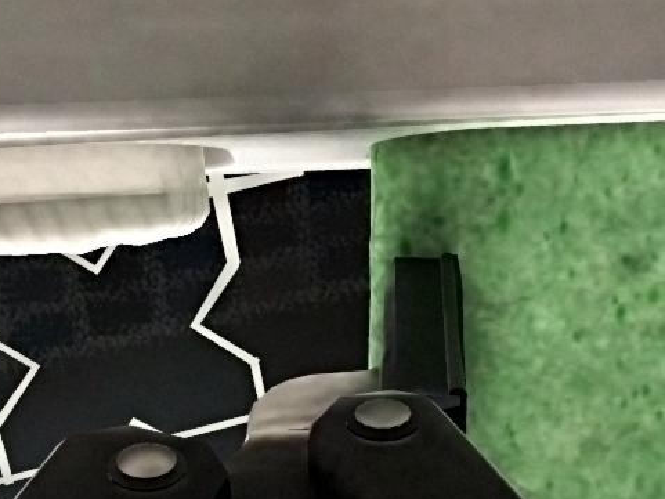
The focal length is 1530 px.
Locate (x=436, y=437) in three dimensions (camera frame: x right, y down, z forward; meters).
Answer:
(0.008, 0.014, 0.117)

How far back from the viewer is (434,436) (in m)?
0.118

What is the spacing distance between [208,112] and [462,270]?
0.039 meters

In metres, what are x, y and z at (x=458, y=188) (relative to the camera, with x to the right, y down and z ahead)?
(0.013, -0.006, 0.155)

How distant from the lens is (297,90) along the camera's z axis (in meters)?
0.129

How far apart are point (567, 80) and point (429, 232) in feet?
0.103

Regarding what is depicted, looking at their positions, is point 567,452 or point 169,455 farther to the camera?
point 567,452

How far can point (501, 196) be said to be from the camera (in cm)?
15.5

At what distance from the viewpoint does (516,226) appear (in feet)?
0.510

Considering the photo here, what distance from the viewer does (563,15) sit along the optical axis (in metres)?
0.129

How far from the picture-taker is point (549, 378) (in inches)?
6.18

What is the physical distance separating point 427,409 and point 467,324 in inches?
1.46

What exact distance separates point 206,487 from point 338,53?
38 mm

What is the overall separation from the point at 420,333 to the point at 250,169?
4.7 cm

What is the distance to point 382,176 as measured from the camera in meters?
0.156

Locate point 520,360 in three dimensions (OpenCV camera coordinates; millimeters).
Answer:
(19, 11, 157)

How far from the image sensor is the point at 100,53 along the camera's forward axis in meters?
0.128

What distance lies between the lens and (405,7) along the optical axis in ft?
0.422

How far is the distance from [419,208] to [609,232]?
0.064 feet

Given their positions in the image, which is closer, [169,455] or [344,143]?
[169,455]
